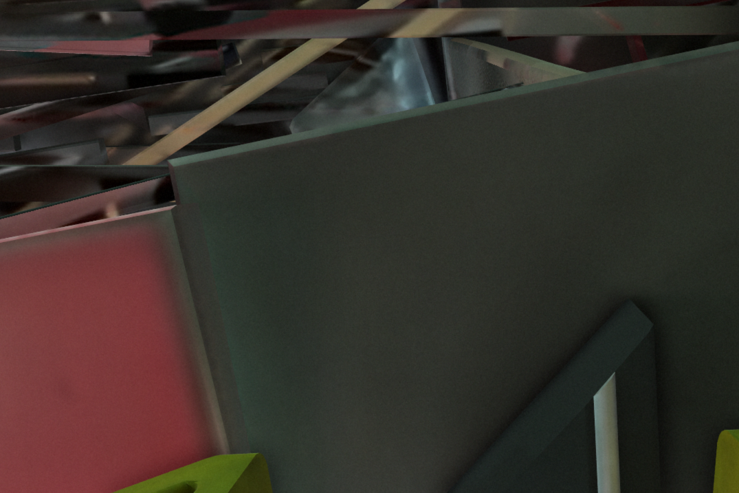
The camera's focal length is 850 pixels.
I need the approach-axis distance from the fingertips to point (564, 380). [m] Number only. 0.015
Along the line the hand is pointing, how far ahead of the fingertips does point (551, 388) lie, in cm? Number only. 1.6
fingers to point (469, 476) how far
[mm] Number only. 16
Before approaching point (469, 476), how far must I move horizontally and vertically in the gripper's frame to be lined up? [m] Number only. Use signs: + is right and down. (-0.002, 0.011)
